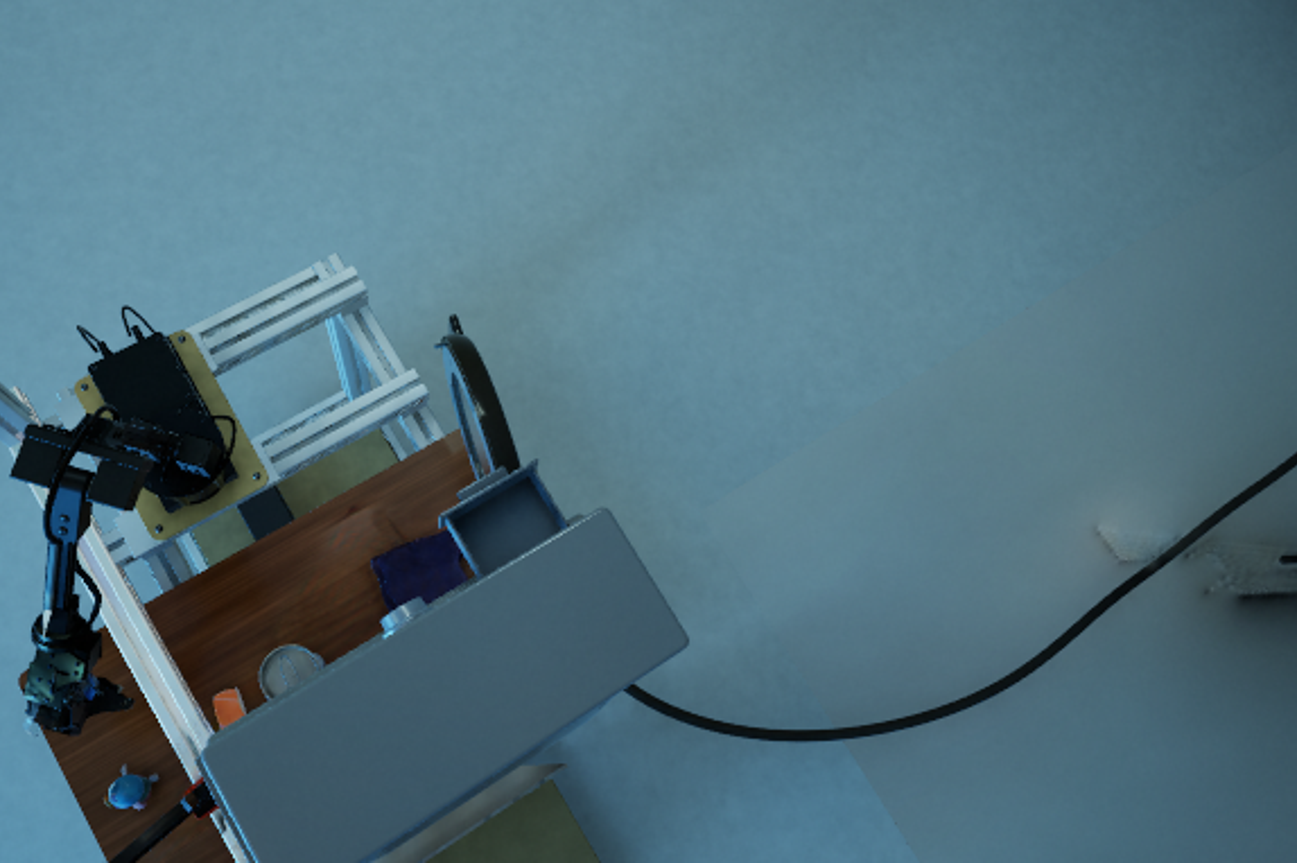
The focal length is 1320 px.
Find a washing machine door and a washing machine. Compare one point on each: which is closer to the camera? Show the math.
Washing machine door: at (484, 423), depth ≈ 131.0 cm
Washing machine: at (493, 710), depth ≈ 109.0 cm
Compare the depths: 109.0 < 131.0
Closer: washing machine
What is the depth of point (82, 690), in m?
1.289
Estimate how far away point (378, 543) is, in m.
1.592
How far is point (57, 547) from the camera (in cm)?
116.4
